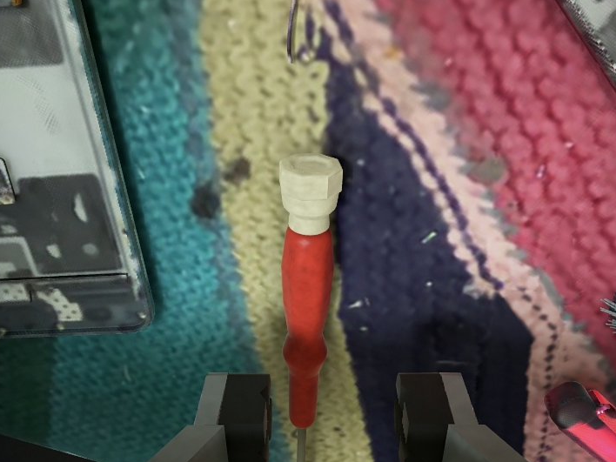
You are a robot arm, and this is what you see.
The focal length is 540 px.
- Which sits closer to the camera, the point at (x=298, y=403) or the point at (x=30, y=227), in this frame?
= point at (x=30, y=227)
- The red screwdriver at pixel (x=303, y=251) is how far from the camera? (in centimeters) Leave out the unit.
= 13.8
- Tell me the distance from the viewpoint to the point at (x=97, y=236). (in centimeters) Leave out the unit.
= 14.7
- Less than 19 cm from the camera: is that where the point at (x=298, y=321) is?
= yes
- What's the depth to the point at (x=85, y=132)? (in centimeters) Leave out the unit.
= 13.3
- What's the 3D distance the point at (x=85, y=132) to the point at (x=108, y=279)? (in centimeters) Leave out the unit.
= 4.2
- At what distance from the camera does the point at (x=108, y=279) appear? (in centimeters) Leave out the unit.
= 15.2
